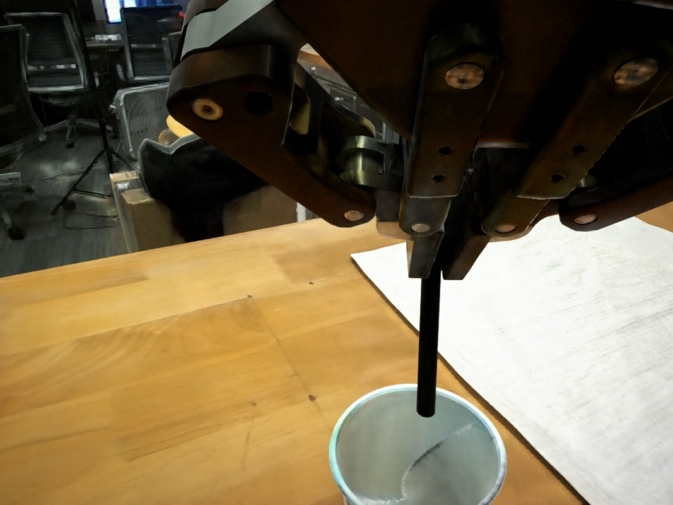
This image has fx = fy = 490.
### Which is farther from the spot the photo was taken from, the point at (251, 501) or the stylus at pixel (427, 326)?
The point at (251, 501)

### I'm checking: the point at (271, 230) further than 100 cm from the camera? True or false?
False

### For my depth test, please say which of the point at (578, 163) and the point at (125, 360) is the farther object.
The point at (125, 360)

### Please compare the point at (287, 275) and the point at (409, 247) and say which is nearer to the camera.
The point at (409, 247)

